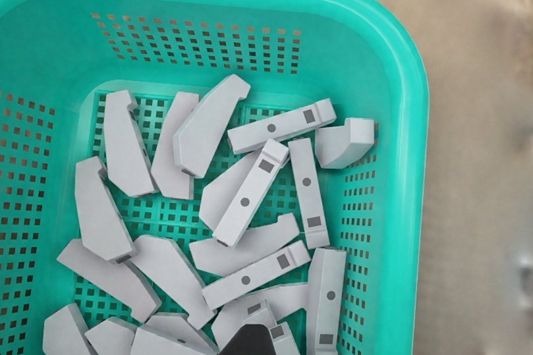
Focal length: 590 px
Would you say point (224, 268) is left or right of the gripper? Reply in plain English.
Going by the photo, left.
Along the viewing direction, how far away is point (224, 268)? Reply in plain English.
Its depth is about 22.5 cm.
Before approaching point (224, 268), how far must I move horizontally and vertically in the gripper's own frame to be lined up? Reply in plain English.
Go 2.1 cm left and 5.0 cm down.
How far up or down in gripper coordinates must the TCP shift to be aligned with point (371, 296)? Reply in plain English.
Shift 3.8 cm down.
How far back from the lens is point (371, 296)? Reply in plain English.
The camera is 19.0 cm from point (371, 296).
